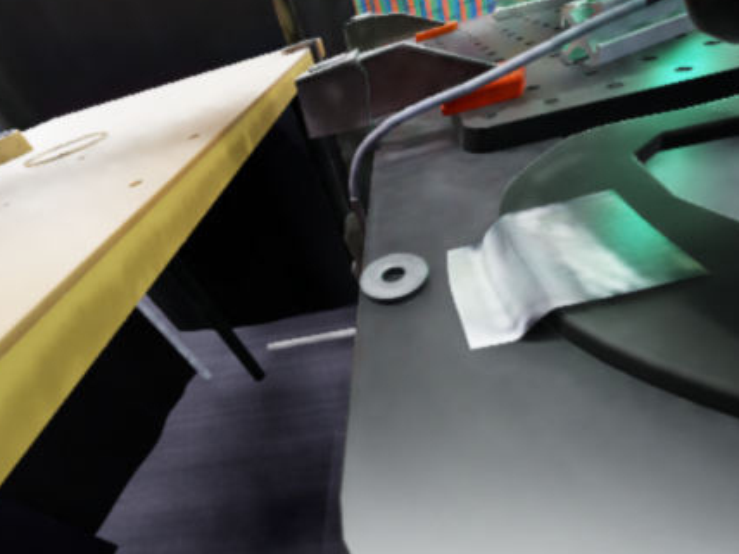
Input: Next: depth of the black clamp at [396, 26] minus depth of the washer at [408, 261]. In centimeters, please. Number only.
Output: 24.2
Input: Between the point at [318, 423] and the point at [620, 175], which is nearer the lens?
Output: point at [620, 175]
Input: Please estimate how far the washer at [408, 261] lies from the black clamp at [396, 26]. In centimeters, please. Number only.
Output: 33.3
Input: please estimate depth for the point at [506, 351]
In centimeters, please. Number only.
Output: 7.7
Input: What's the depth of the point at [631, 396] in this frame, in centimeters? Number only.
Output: 6.3
